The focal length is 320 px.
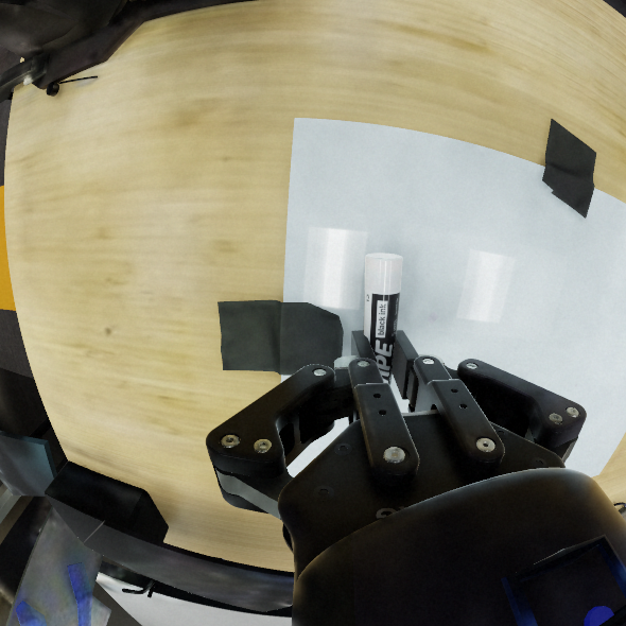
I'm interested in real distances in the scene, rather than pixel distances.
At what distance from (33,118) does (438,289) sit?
0.327 metres

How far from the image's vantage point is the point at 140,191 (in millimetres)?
167

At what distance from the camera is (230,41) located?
13.4 centimetres

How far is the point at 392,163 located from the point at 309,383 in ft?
0.405

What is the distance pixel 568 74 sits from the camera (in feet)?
0.403

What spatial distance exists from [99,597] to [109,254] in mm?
1934

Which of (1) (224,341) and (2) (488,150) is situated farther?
(1) (224,341)

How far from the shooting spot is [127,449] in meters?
0.241

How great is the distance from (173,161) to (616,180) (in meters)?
0.314

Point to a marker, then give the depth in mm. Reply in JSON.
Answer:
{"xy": [386, 294], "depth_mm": 146}

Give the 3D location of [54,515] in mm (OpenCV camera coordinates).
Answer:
(-471, 358, 348)

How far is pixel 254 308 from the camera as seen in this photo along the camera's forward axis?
0.188m

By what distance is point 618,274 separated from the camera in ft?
0.541

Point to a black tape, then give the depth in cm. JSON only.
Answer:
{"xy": [297, 329], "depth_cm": 18.7}

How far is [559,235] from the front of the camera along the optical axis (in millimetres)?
161

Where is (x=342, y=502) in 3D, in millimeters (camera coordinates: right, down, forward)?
(7, 44, 65)

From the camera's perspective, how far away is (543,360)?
0.192 metres

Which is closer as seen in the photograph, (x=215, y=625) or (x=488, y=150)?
(x=488, y=150)

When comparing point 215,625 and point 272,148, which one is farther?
point 215,625
